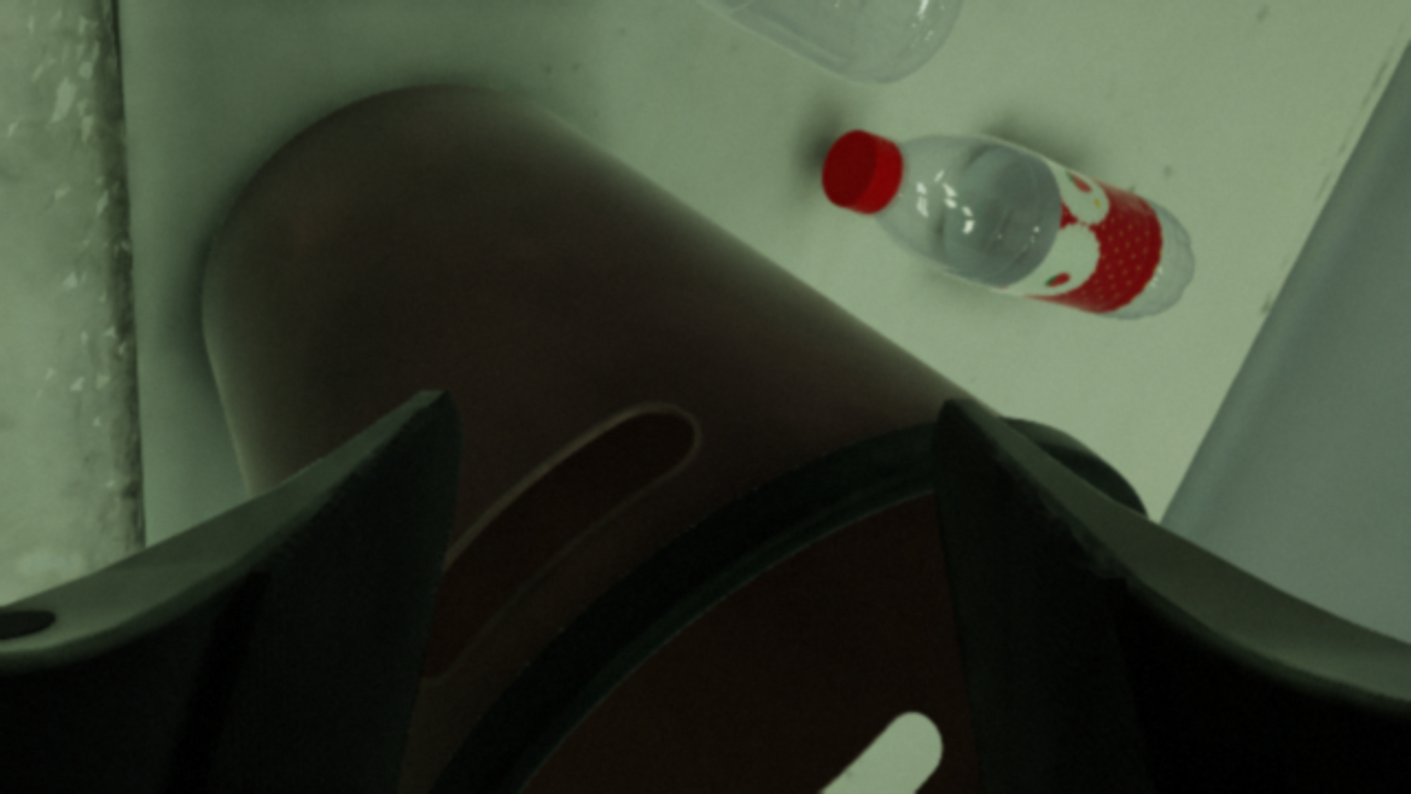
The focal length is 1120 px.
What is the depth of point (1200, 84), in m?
0.60
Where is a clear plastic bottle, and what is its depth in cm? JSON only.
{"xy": [949, 199], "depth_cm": 46.3}
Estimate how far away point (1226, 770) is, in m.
0.07
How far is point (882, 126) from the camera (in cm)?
49.4
